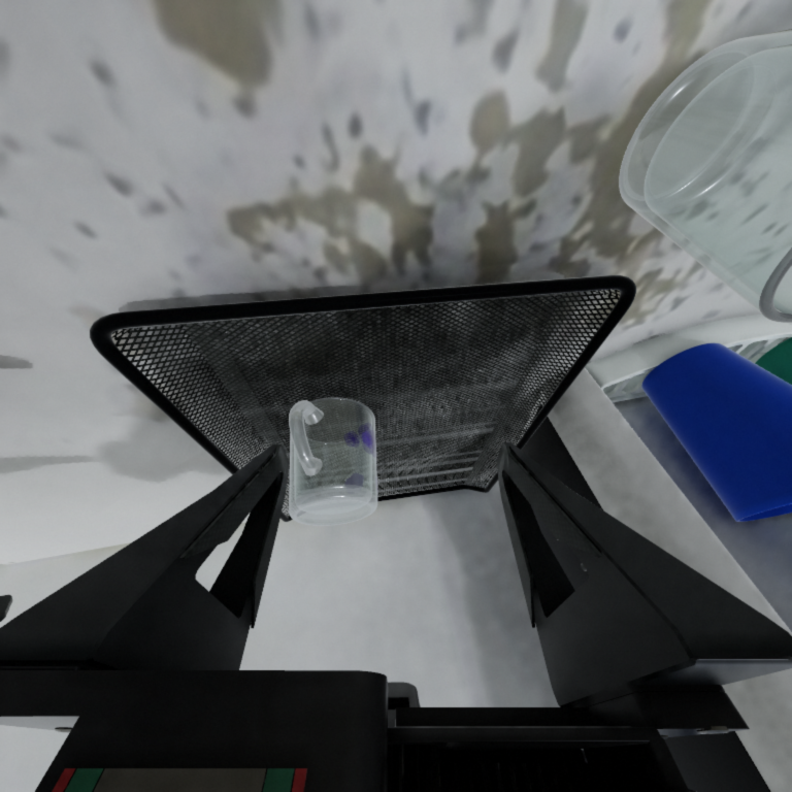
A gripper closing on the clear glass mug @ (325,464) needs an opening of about 6.3 centimetres.
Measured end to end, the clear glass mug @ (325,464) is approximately 9.9 centimetres.
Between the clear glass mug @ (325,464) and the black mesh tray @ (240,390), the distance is 8.3 centimetres.
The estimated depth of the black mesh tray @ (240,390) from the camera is 20.2 centimetres.
